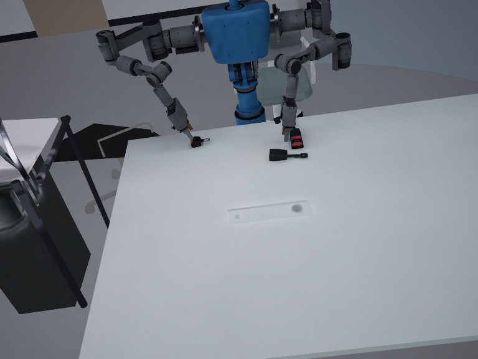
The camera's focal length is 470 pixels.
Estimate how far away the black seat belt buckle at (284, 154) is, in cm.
191.5
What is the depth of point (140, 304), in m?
1.477
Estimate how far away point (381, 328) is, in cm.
129.8
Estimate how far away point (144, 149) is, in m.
2.163
